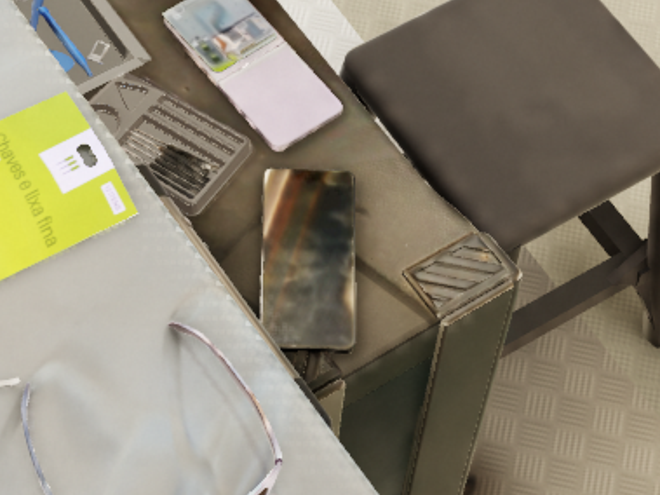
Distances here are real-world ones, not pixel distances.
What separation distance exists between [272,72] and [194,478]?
0.527m

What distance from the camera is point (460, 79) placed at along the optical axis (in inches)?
81.02

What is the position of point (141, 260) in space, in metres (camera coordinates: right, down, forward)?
(-0.125, 0.009, 1.326)

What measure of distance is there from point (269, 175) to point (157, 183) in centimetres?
9.8

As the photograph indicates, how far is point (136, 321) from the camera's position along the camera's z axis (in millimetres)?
1304

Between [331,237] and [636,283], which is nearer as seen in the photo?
[331,237]

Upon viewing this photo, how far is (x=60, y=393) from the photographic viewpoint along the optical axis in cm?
127.8

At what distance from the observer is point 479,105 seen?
80.42 inches

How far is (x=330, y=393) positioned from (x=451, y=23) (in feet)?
2.157

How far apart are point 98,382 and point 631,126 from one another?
0.907 meters

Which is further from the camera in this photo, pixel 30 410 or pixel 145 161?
pixel 145 161

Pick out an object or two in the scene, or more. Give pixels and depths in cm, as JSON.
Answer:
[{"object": "dark rectangular slab", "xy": [305, 300], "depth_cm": 157.8}, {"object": "dark brown stool", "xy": [533, 105], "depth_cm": 204.6}, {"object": "folding phone", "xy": [276, 107], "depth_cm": 167.2}, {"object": "compartment tray", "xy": [197, 131], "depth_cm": 165.4}, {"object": "shallow rectangular tray", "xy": [79, 18], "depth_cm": 171.6}]

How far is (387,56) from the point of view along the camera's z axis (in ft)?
6.784

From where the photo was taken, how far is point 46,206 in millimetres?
1340

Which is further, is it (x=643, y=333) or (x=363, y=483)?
(x=643, y=333)

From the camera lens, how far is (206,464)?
125.7 cm

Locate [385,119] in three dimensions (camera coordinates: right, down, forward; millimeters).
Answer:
(57, -130, 2045)

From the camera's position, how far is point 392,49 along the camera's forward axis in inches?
81.60
